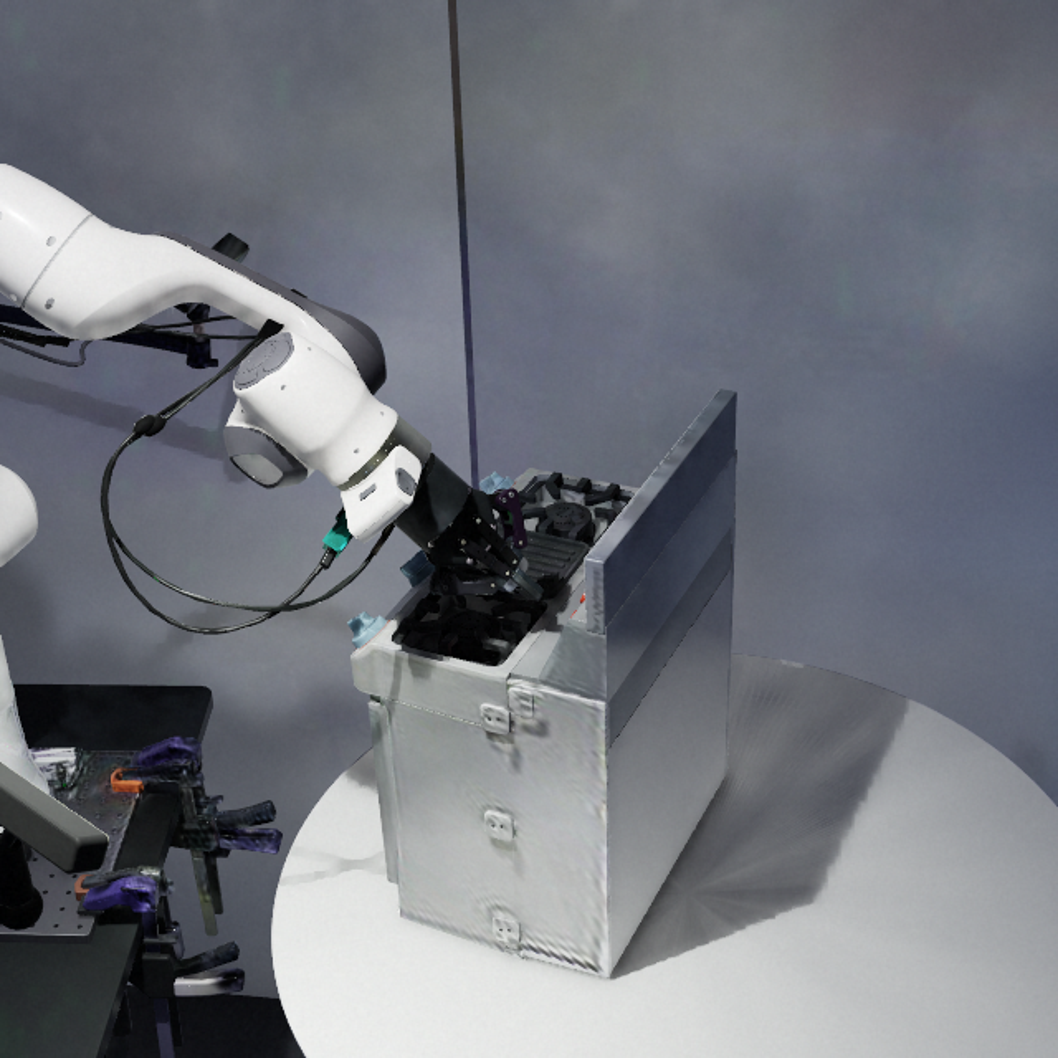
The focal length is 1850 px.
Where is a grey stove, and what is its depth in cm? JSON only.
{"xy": [589, 708], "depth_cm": 174.3}
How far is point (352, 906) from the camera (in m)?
2.031
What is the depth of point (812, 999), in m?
1.896
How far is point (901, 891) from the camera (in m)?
2.024
